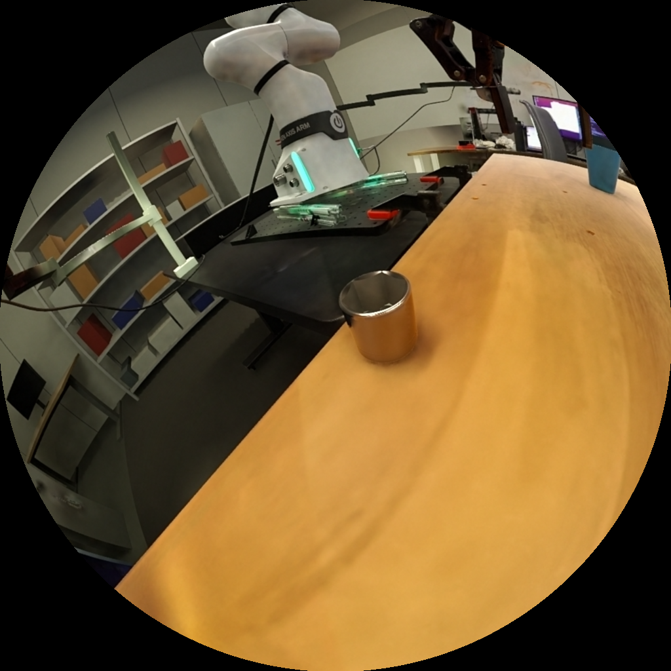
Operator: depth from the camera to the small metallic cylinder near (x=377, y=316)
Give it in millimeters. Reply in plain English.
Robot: The estimated depth of the small metallic cylinder near (x=377, y=316) from the camera is 73 mm.
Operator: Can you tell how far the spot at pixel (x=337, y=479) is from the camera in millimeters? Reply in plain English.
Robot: The range from the camera to the spot at pixel (x=337, y=479) is 66 mm.
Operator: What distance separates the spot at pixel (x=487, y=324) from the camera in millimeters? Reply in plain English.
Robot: The camera is separated from the spot at pixel (x=487, y=324) by 87 mm.
